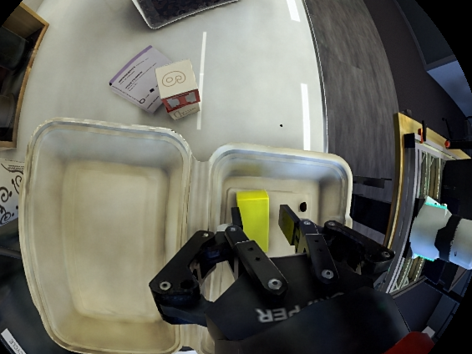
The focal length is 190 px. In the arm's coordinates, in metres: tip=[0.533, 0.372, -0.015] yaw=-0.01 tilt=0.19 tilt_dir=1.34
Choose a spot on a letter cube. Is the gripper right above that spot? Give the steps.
Letter cube: at (189, 110)
Going straight down, the gripper lands at: (255, 211)
Error right in the picture ≈ -0.061 m
Error up in the picture ≈ 0.104 m
Picture right, in the arm's axes = (cos(yaw), sin(yaw)) = (cos(-0.01), sin(-0.01)) = (1.000, -0.010)
Picture up, in the arm's axes = (-sin(yaw), cos(yaw)) = (0.010, 1.000)
Move = error right * picture right + error up * picture up = -0.061 * (1.000, -0.010) + 0.104 * (0.010, 1.000) = (-0.060, 0.105) m
Goal = tip + move = (0.533, 0.372) + (-0.060, 0.105) = (0.473, 0.477) m
Distance to move = sqrt((-0.060)^2 + 0.105^2) = 0.121 m
Lined up (within 0.02 m)? 0.121 >= 0.02, so no
